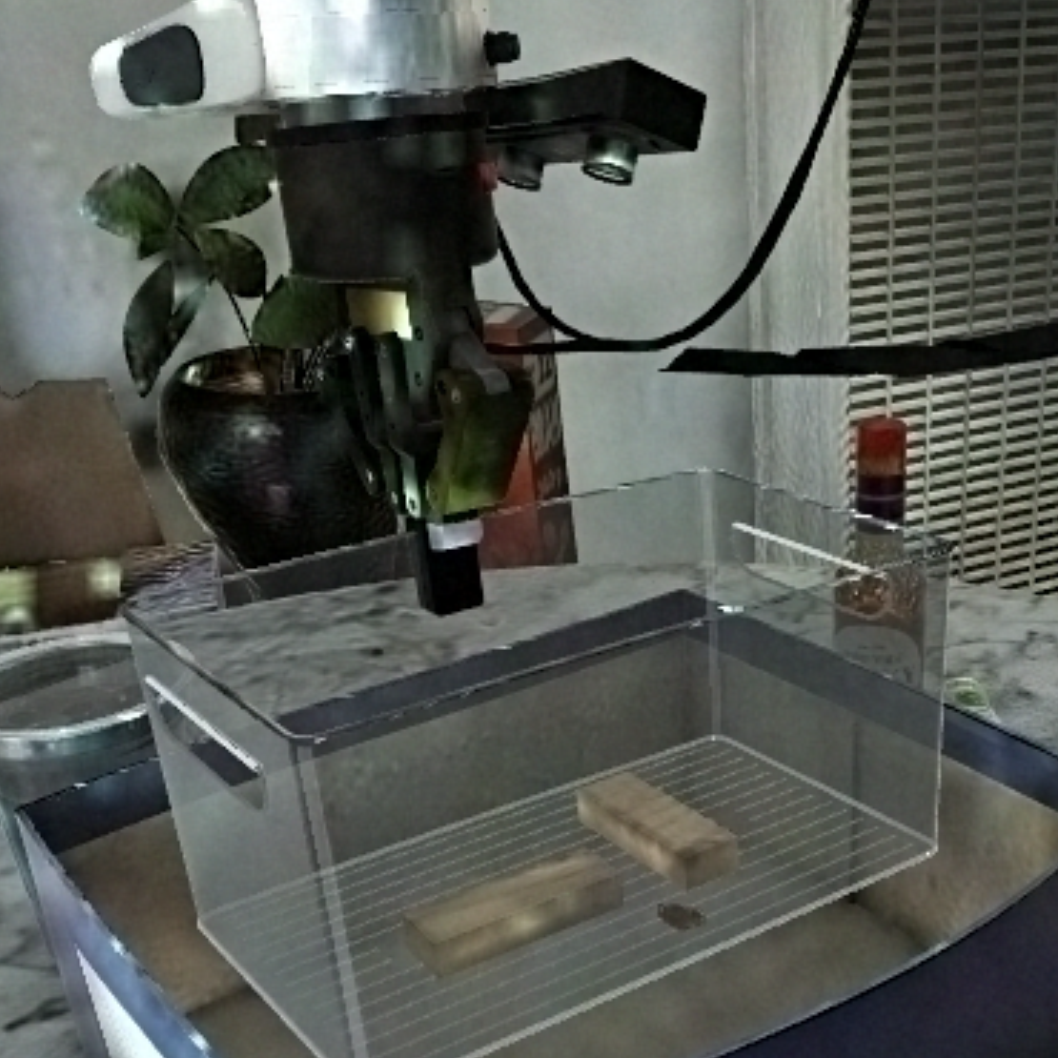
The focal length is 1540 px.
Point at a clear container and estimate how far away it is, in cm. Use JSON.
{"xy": [444, 887], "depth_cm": 45.6}
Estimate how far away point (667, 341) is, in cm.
67.5
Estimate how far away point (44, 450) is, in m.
1.128
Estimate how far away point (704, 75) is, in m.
1.602
